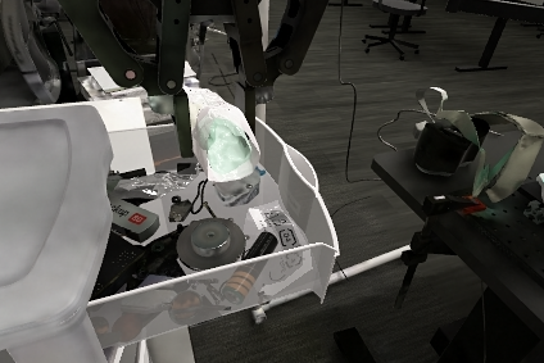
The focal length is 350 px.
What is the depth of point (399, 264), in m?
1.38
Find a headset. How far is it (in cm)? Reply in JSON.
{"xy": [454, 151], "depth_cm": 57.7}
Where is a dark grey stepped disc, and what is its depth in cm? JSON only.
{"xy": [208, 253], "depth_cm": 21.6}
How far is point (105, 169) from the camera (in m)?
0.21
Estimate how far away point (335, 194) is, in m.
1.71
